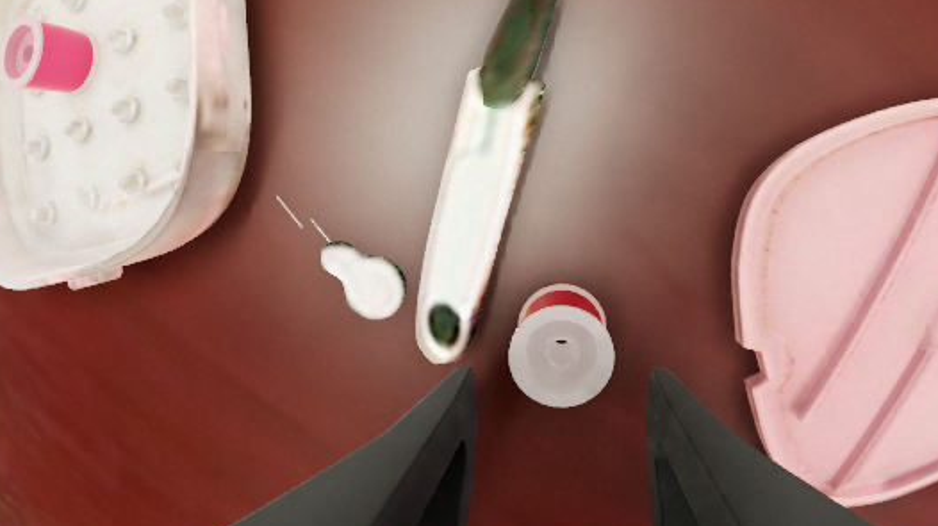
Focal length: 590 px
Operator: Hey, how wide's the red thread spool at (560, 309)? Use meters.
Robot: Roughly 0.022 meters.
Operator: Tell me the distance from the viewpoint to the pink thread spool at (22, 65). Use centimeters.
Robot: Its depth is about 11.9 centimeters.
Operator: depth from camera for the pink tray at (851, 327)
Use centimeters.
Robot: Around 14.7 centimeters.
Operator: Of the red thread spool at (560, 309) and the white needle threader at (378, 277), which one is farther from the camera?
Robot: Farther: the white needle threader
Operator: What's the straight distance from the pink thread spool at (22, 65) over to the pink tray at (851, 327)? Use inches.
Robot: Roughly 10.1 inches.
